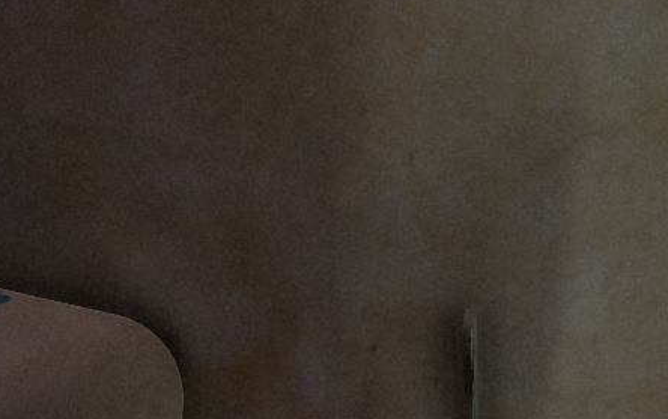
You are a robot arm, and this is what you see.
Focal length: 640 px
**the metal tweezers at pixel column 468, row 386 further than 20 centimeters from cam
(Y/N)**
N

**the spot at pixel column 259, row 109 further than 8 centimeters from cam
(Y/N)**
Y

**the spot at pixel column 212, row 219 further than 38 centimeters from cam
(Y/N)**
N

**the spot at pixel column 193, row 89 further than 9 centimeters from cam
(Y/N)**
Y

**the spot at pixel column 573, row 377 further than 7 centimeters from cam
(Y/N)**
Y

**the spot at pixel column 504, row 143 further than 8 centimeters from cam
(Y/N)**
Y

